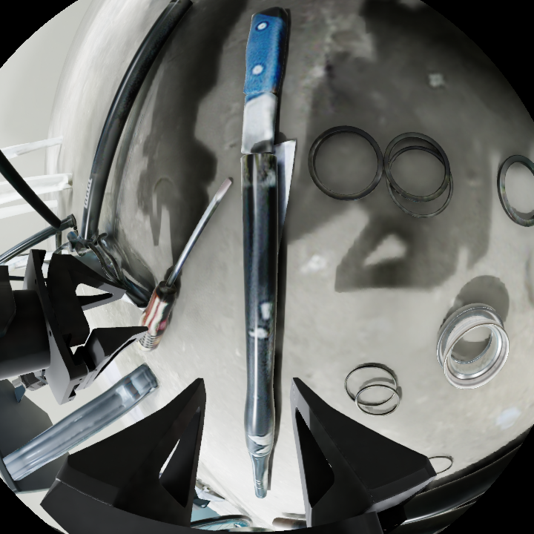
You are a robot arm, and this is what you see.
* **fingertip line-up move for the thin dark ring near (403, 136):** Right: 0.078 m, up: 0.126 m.
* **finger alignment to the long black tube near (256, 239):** Right: 0.005 m, up: 0.067 m.
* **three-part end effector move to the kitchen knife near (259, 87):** Right: 0.007 m, up: 0.162 m, forward: 0.048 m.
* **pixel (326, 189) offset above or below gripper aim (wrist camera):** Up: 0.096 m.
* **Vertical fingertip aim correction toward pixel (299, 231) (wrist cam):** Up.
